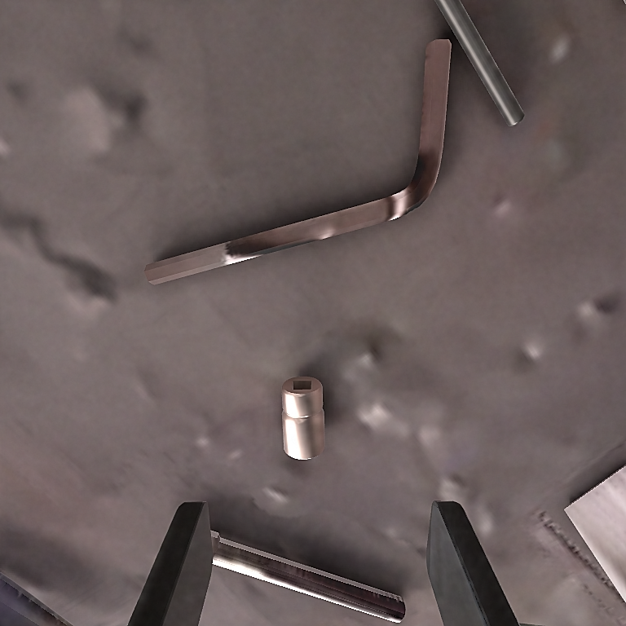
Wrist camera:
The Euclidean distance from the small metal socket at [297, 408] to the steel rod at [342, 595] measures 3.6 inches.
Between the allen key at [433, 102] and the steel rod at [342, 595], the one lying at greater depth is the steel rod.
The 3D distance between the surface at [385, 203] and the allen key at [433, 102] comes to 1.2 inches.
The surface at [323, 574] sits 6.1 inches from the camera.
In the real scene, the surface at [467, 603] and the surface at [467, 541] are separated by 0.4 inches, point to point.
Between the small metal socket at [297, 408] and the surface at [467, 541], the one closer to the camera is the surface at [467, 541].
Of the surface at [260, 575] and the surface at [467, 603], the more remote from the camera is the surface at [260, 575].
